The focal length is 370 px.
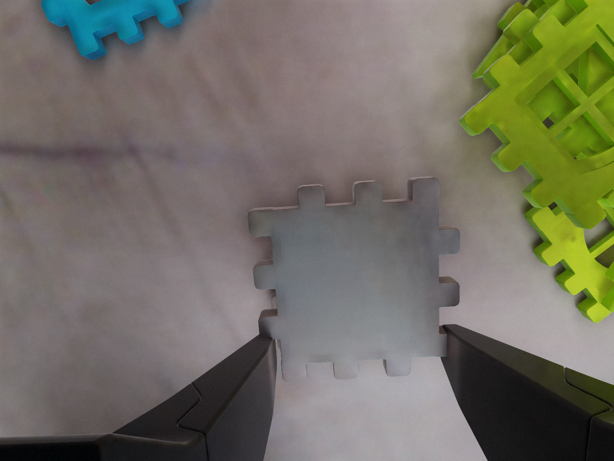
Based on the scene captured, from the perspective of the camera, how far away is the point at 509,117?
10.4cm

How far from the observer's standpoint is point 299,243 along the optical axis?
0.313ft

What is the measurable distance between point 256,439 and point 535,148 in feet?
0.34

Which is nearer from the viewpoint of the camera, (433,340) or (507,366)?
(507,366)

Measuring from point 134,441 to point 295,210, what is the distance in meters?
0.06

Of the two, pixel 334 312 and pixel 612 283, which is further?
pixel 612 283

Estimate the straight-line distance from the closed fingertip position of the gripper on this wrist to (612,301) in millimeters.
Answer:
98

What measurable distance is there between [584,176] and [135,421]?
4.88 inches

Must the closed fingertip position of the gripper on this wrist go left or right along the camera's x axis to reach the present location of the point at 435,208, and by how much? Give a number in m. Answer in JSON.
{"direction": "right", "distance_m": 0.020}

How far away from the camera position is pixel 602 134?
10.5cm

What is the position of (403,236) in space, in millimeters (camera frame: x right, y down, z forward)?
(25, 2, 95)

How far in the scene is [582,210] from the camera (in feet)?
0.35

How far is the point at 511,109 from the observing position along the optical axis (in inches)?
4.08

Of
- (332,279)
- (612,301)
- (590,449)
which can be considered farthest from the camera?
(612,301)

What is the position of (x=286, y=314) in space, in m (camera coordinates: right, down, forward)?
(-0.005, 0.022, 0.099)

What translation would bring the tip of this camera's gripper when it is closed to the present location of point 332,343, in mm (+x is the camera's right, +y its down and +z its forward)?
(-6, -3, -6)

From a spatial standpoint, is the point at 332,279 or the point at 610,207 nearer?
the point at 332,279

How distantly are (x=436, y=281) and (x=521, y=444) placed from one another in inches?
1.53

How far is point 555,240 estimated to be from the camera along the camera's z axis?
0.13 m

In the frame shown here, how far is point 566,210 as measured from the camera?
0.11 metres

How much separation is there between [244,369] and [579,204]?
102mm

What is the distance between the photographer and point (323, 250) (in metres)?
0.10

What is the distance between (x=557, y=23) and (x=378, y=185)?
6.7cm

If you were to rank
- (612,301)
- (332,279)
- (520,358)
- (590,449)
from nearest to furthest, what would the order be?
(590,449) → (520,358) → (332,279) → (612,301)

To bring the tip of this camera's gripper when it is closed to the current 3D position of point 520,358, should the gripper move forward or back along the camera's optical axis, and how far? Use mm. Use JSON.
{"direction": "back", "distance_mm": 31}

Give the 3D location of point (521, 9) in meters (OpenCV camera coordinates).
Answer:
(0.068, -0.070, 0.118)

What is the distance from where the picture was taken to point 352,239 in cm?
9.5
